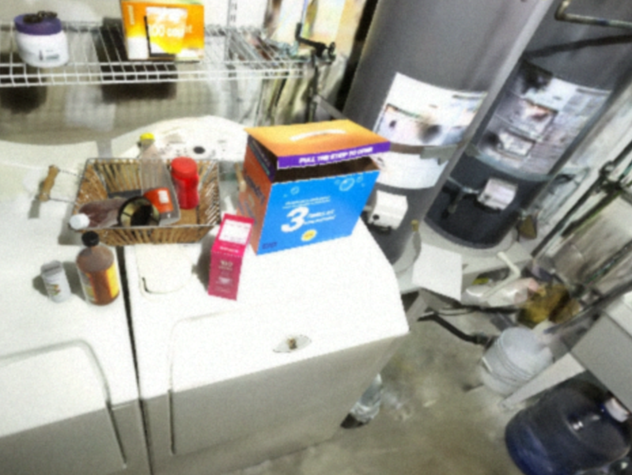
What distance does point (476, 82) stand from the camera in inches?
47.69

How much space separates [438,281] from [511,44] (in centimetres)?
97.5

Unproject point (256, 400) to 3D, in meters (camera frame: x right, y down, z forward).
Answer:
(-0.154, 0.415, 1.018)

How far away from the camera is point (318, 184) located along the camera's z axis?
0.922m

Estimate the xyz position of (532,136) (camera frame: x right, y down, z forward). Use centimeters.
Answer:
(80.6, -37.9, 162.6)

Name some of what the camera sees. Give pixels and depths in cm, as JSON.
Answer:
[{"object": "yellow capped bottle", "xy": [165, 198], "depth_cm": 95.1}, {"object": "amber bottle", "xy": [95, 287], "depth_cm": 76.1}, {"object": "detergent box", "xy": [314, 161], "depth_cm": 85.2}, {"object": "white machine", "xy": [326, 359], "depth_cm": 99.9}, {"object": "small white can", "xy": [57, 281], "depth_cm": 75.3}, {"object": "blue water jug", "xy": [547, 443], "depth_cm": 165.5}]

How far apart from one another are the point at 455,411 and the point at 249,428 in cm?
113.0

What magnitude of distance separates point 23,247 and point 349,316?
78.6cm

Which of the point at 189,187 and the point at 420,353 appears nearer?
the point at 189,187

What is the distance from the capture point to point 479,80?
121.1 cm

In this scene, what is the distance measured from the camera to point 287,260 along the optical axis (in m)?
1.028

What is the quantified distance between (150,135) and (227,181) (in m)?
0.264

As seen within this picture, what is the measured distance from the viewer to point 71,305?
2.620ft

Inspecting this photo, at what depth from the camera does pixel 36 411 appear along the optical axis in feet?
2.310

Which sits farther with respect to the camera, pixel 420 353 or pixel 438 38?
pixel 420 353

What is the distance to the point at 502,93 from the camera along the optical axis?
162.7cm

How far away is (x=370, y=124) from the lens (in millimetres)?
1354

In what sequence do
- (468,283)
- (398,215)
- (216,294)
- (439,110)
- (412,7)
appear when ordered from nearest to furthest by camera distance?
(216,294), (412,7), (439,110), (398,215), (468,283)
